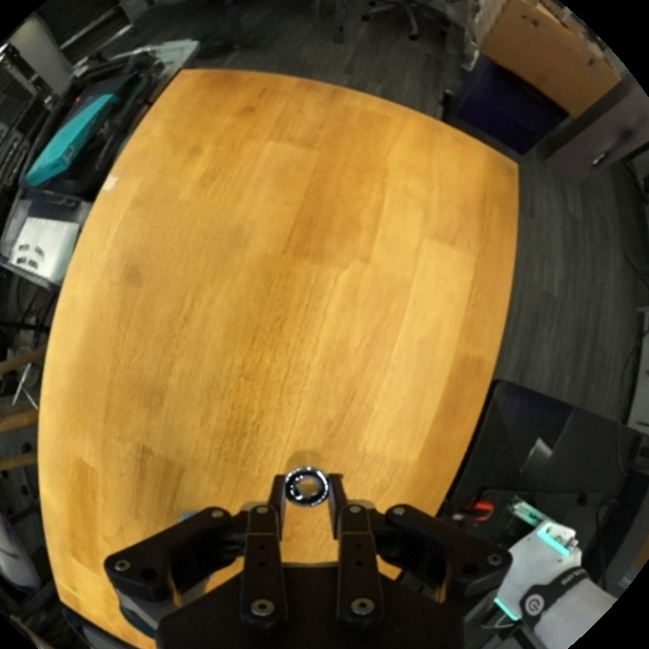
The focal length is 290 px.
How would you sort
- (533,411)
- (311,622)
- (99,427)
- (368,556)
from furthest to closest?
(533,411) > (99,427) > (368,556) > (311,622)

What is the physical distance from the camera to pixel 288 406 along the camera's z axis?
0.302 metres

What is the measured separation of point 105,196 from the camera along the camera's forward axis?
0.297 m

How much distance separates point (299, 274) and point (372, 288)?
8.4 cm

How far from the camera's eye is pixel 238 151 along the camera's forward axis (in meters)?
0.315

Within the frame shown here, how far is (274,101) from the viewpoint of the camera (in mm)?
324

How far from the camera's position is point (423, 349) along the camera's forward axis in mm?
317

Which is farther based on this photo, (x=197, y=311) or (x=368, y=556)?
(x=197, y=311)

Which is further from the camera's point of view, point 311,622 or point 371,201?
point 371,201

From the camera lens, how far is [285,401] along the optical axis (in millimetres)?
302

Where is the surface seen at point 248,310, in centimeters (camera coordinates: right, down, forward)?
(-8.2, -1.5, 30.5)

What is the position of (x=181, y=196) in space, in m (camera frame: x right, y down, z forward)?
(-0.178, -0.164, 0.306)

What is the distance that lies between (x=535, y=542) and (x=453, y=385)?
1.114 feet

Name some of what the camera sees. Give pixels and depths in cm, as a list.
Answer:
- shiny metal cylinder [312,493]: 14.0 cm
- stool [34,357]: 64.9 cm

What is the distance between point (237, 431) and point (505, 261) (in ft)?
1.330

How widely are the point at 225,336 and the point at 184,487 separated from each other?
0.660 feet

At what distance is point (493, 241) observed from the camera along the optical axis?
0.335m

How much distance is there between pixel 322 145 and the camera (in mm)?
324
